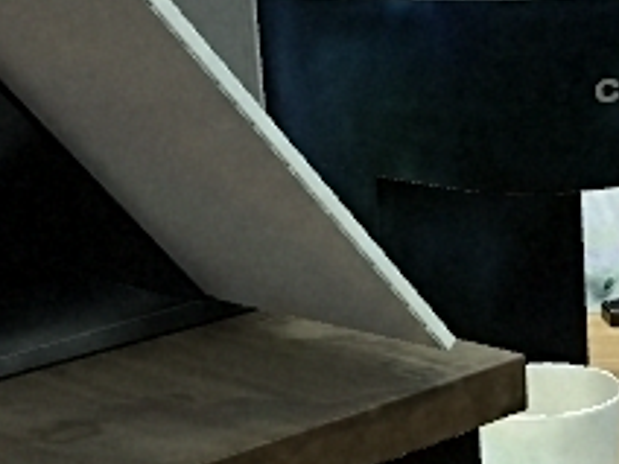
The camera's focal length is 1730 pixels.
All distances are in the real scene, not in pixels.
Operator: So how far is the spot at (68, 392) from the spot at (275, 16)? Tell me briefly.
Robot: About 35.1 cm apart.
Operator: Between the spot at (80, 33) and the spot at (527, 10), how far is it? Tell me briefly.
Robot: Close to 28.9 cm.
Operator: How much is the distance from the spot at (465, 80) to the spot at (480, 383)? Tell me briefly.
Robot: approx 25.1 cm
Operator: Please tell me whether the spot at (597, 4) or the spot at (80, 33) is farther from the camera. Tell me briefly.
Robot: The spot at (597, 4), by depth.
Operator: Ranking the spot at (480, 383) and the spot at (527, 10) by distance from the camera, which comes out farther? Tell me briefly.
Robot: the spot at (527, 10)
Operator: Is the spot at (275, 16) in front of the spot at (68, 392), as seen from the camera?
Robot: No
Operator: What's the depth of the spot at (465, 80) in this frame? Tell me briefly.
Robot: It's about 68.4 cm away.
